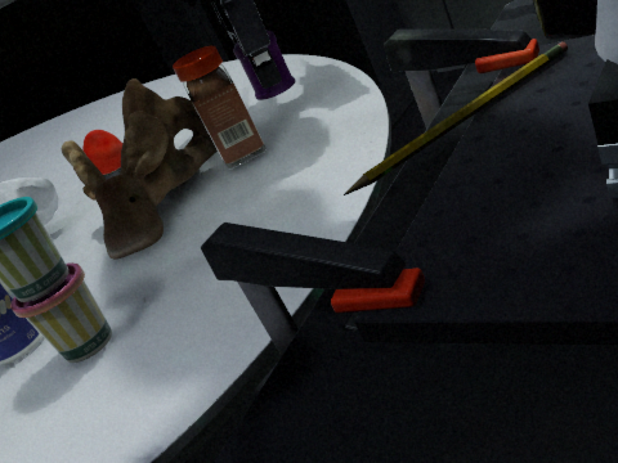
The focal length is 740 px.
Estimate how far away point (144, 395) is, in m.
0.453
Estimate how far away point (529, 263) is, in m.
0.317
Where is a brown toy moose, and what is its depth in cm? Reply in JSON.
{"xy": [142, 181], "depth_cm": 64.8}
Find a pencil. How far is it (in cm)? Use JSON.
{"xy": [430, 134], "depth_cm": 44.8}
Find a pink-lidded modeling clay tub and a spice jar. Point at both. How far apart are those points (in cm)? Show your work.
Pink-lidded modeling clay tub: pixel (88, 326), depth ≈ 50.6 cm
Spice jar: pixel (237, 131), depth ≈ 70.0 cm
Difference across the image ≈ 17.3 cm
Depth difference = 70.0 - 50.6 = 19.4 cm
Straight-line distance = √(difference across the image² + depth difference²) = √(17.3² + 19.4²) = 26.0 cm
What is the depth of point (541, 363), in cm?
28.4
